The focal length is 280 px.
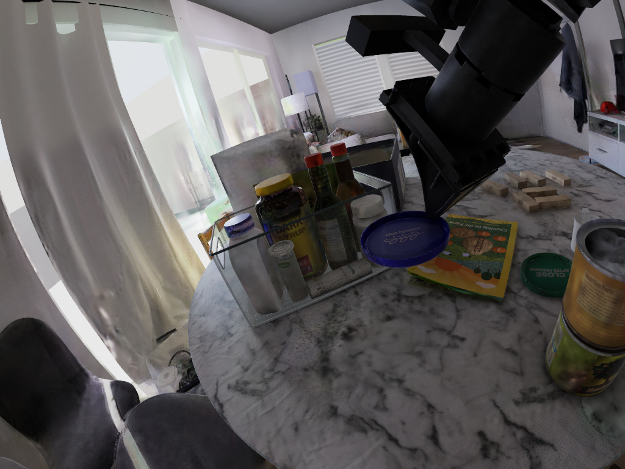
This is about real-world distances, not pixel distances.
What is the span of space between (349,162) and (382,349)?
26.8cm

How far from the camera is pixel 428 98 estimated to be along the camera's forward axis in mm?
177

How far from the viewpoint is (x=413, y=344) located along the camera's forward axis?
26.8 cm

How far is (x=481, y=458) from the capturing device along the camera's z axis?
137mm

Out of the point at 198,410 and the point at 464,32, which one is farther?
the point at 198,410

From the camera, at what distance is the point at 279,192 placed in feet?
1.237

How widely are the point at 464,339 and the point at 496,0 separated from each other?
0.288m

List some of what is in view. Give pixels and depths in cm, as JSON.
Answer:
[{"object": "blue lid", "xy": [417, 228], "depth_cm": 26.2}]

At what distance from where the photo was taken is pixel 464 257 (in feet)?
1.145

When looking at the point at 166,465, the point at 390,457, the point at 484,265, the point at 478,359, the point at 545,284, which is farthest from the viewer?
the point at 166,465

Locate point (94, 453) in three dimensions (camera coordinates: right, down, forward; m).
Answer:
(-0.590, 0.593, 0.426)

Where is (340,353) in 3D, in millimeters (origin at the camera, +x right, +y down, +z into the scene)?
(31, 132, 289)

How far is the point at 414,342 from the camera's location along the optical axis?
0.270 metres

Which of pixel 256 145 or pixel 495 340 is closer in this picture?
pixel 495 340

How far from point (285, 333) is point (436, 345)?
185 mm

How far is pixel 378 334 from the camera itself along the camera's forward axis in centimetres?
29.9

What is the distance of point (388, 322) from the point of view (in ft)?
1.015

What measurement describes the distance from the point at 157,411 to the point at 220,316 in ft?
1.511
